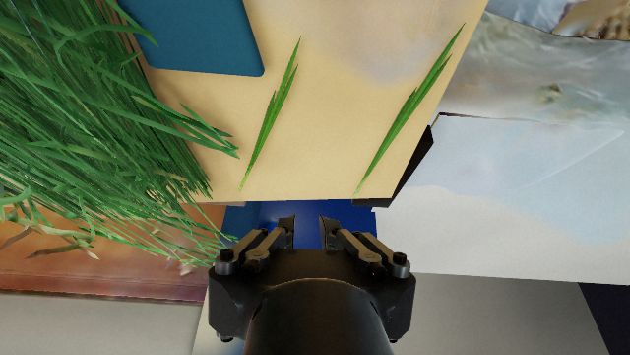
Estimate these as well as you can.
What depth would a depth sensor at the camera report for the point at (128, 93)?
19.8 centimeters
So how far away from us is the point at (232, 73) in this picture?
19.5 centimeters
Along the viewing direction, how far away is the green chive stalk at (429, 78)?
20.1 centimeters
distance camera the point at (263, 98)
23.0 centimeters
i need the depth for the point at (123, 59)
17.6 centimeters
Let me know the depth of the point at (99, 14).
16.6 centimeters
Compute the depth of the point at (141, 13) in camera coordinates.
16.1 centimeters
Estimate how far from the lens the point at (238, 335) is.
10.6 centimeters
